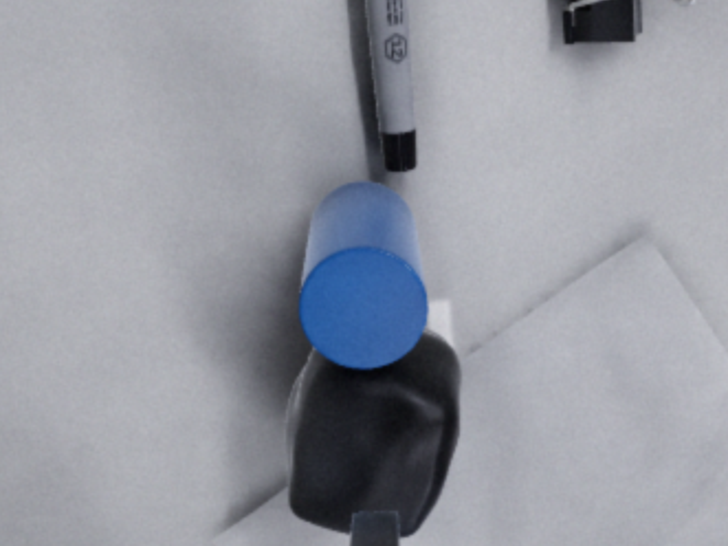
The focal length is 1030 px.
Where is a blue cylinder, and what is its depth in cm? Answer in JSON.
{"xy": [342, 296], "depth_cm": 23.4}
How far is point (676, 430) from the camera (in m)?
0.32
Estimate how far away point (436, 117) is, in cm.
27.7
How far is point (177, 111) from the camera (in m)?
0.27
